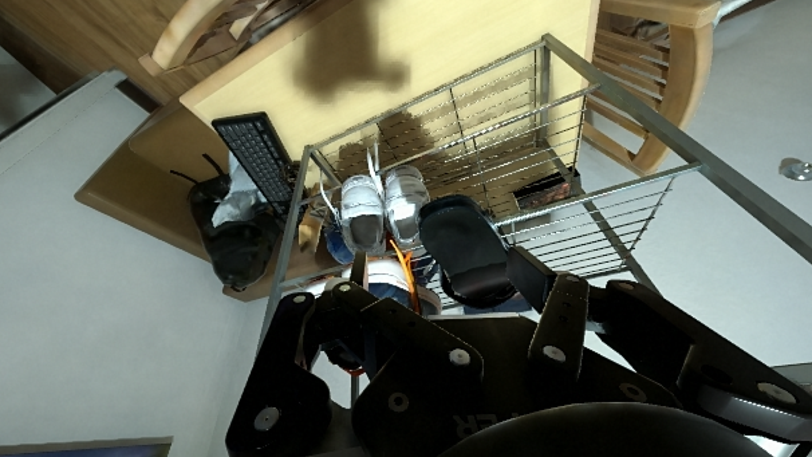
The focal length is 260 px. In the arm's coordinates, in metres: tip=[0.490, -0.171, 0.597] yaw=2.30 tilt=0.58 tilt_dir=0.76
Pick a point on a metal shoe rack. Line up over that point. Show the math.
Metal shoe rack: pixel (801, 232)
Going straight down, the gripper lands at: (386, 17)
Gap right in the image ≈ 0.333 m
Gap up in the image ≈ -0.037 m
Image right, in the arm's axes = (cos(yaw), sin(yaw)) = (cos(2.30), sin(2.30)) = (-0.666, 0.746)
Image up, in the arm's axes = (-sin(yaw), cos(yaw)) = (-0.746, -0.666)
Move = gap right * image right + gap up * image up = 0.333 * (-0.666, 0.746) + (-0.037) * (-0.746, -0.666) = (-0.194, 0.273) m
New position = tip + move = (0.490, -0.171) + (-0.194, 0.273) = (0.296, 0.102) m
Length of the move = sqrt((-0.194)^2 + 0.273^2) = 0.335 m
Already lined up (within 0.02 m)? 0.335 >= 0.02, so no
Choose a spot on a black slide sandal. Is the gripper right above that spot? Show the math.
Black slide sandal: pixel (464, 227)
Going straight down, the gripper lands at: (386, 17)
Gap right in the image ≈ 0.067 m
Gap up in the image ≈ -0.101 m
Image right, in the arm's axes = (cos(yaw), sin(yaw)) = (cos(2.30), sin(2.30)) = (-0.666, 0.746)
Image up, in the arm's axes = (-sin(yaw), cos(yaw)) = (-0.746, -0.666)
Move = gap right * image right + gap up * image up = 0.067 * (-0.666, 0.746) + (-0.101) * (-0.746, -0.666) = (0.031, 0.117) m
New position = tip + move = (0.490, -0.171) + (0.031, 0.117) = (0.521, -0.054) m
Length of the move = sqrt(0.031^2 + 0.117^2) = 0.121 m
Lined up (within 0.02 m)? 0.121 >= 0.02, so no
